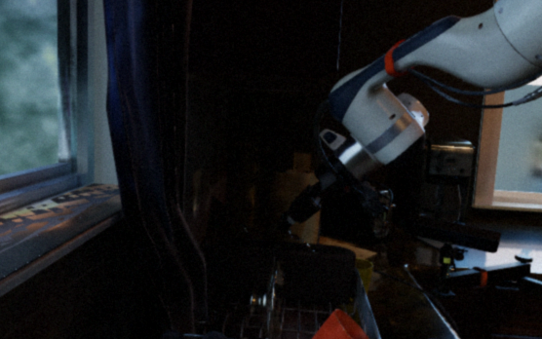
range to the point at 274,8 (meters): 0.99
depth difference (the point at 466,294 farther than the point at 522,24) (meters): 0.82
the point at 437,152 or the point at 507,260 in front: point at 507,260
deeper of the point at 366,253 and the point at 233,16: point at 366,253
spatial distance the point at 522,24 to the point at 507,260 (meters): 1.11
